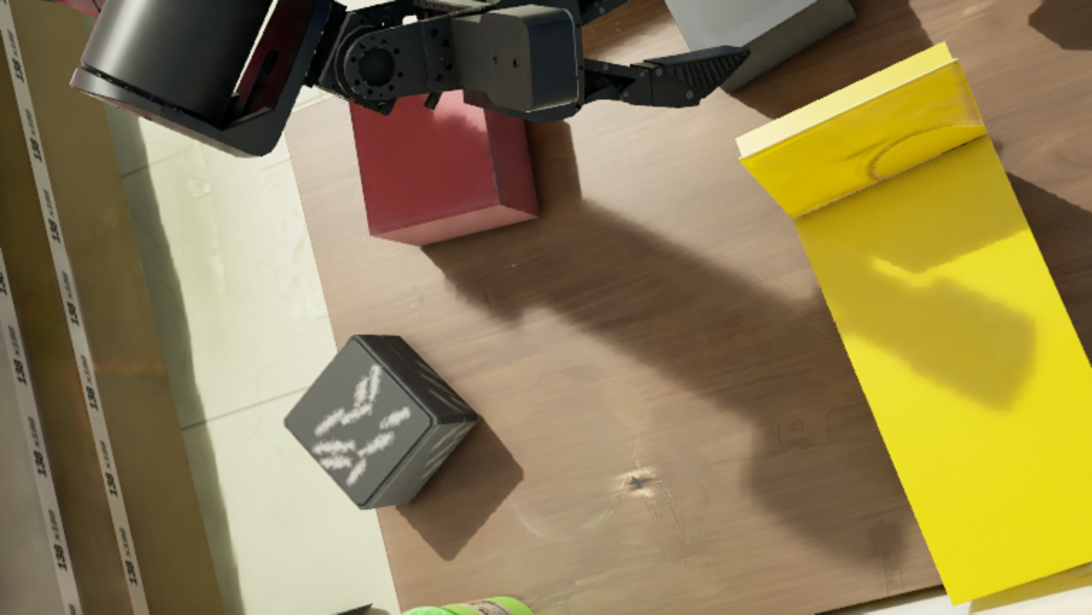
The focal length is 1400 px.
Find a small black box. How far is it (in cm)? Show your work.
Location: (400, 412)
Edge pixels: (324, 367), (432, 475)
Size in the image = √((432 − 324)² + (475 − 367)²) = 153 px
Physical size ≈ 12.4 cm
Distance = focal length × physical size / size in the image = 1400 × 12.4 / 153 = 113.5 cm
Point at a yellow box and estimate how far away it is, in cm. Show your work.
Location: (996, 479)
Edge pixels: (839, 90), (1062, 570)
Size in the image = √((1062 − 839)² + (570 − 90)²) = 529 px
Physical size ≈ 32.8 cm
Distance = focal length × physical size / size in the image = 1400 × 32.8 / 529 = 86.8 cm
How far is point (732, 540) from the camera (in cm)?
105.3
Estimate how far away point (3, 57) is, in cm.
196.7
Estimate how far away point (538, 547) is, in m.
1.11
